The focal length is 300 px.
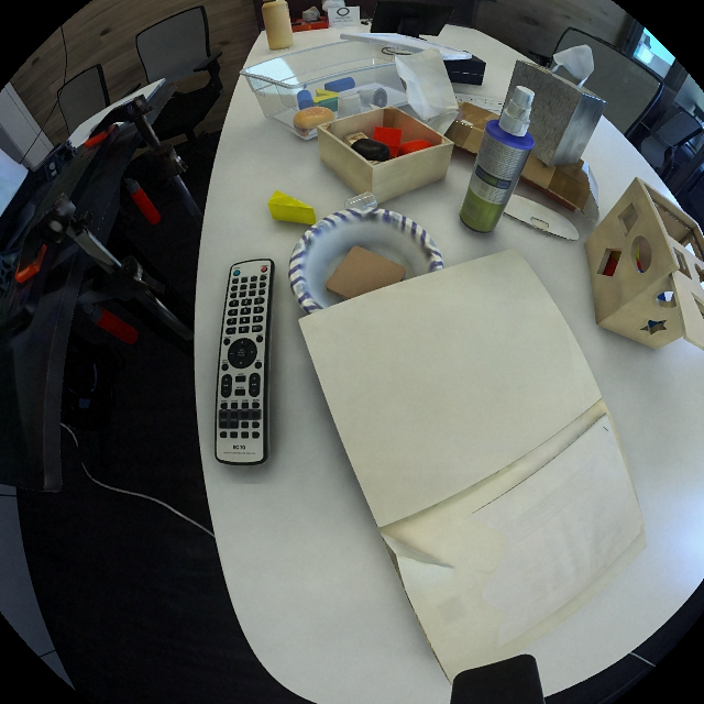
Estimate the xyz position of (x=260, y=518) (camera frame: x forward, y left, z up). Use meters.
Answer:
(0.235, 0.083, -0.150)

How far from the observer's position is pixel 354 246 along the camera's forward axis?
31.2cm

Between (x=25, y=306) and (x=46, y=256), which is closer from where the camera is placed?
(x=25, y=306)

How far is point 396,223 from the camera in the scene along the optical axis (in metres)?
0.295

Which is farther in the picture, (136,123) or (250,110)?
(250,110)

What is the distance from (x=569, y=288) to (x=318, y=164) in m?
0.383

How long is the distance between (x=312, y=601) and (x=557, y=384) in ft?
0.970

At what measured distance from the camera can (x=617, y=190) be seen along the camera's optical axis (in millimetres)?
381

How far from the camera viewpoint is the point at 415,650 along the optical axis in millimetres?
183

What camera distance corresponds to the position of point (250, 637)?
0.190 metres

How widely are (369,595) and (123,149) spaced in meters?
0.528

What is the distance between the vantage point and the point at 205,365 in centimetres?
28.4

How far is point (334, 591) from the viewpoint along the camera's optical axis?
21.1 cm

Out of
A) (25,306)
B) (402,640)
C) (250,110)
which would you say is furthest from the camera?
(250,110)

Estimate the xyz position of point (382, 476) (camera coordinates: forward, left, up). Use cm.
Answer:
(20.9, -2.2, -9.2)

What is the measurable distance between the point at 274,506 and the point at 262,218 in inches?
12.98

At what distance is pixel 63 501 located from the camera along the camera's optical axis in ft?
2.845
